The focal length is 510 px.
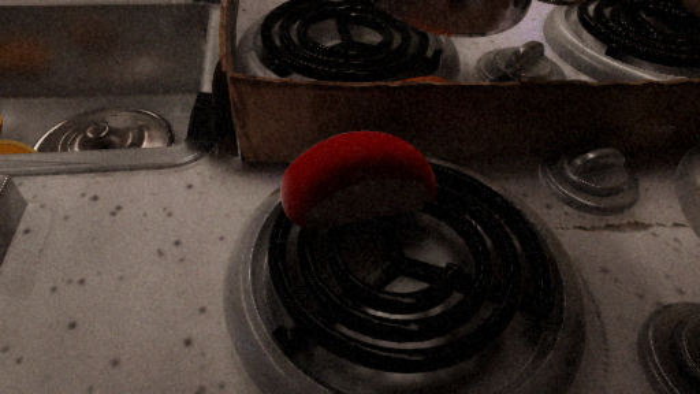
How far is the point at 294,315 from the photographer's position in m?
0.159

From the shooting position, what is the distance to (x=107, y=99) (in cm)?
37.1

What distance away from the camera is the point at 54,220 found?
0.204 metres

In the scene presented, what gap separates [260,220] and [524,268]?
101mm

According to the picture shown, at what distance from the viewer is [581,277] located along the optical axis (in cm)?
19.7

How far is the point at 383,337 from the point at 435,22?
141 mm

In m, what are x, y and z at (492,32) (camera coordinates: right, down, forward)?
(0.065, -0.075, 0.232)

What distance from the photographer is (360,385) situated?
0.156 m

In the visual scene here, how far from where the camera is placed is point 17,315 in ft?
0.570

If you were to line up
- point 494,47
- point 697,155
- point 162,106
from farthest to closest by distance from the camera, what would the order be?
point 162,106, point 494,47, point 697,155

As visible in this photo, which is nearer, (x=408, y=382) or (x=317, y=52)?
(x=408, y=382)

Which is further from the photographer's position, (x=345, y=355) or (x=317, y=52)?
(x=317, y=52)

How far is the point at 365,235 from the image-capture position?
0.199 meters

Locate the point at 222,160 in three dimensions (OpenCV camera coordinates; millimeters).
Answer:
(-58, -17, 234)

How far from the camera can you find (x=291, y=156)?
0.233 meters

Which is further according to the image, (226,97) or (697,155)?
(697,155)

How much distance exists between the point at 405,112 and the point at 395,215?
46 millimetres

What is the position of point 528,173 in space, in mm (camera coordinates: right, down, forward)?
(83, -11, 238)

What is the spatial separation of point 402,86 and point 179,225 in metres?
0.106

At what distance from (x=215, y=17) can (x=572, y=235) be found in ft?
0.813

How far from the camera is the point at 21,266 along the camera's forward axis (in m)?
0.188

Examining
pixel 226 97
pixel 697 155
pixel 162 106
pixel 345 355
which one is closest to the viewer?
pixel 345 355
